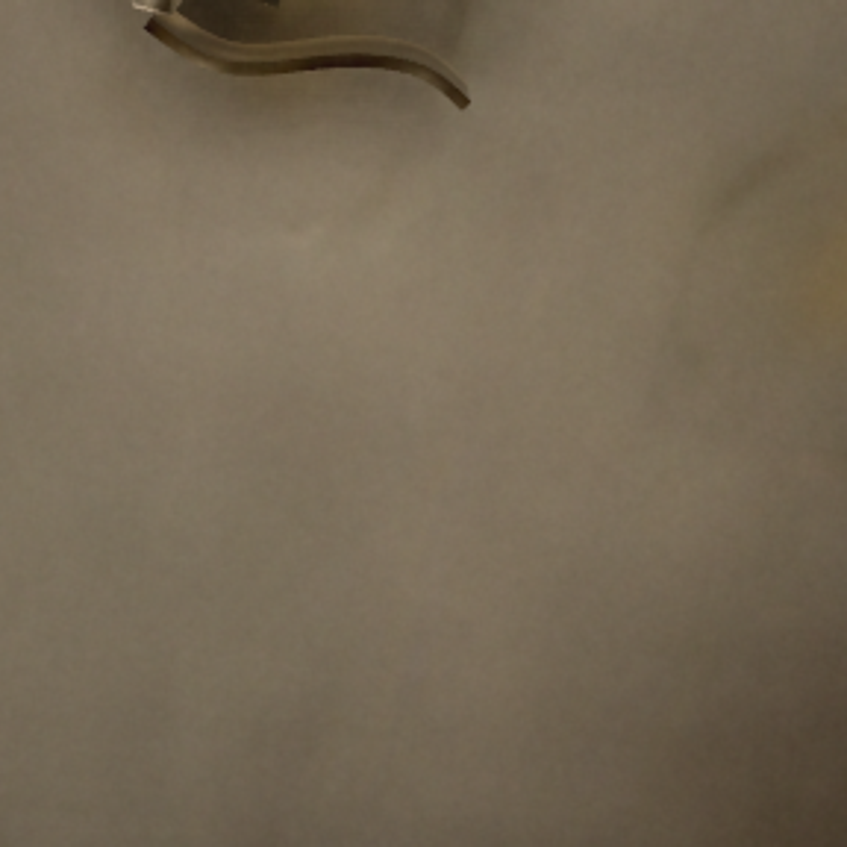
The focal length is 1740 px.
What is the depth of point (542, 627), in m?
0.11
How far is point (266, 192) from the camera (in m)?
0.10
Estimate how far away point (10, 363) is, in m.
0.10
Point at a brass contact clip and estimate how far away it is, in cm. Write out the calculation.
Pixel: (339, 57)
Opposite edges: (144, 27), (467, 83)
Span in pixels = sqrt((467 - 144)^2 + (83 - 27)^2) = 328 px
Real span: about 1.8 cm
Distance from the camera = focal length * real span / span in pixels = 1740 * 1.8 / 328 = 9.5 cm
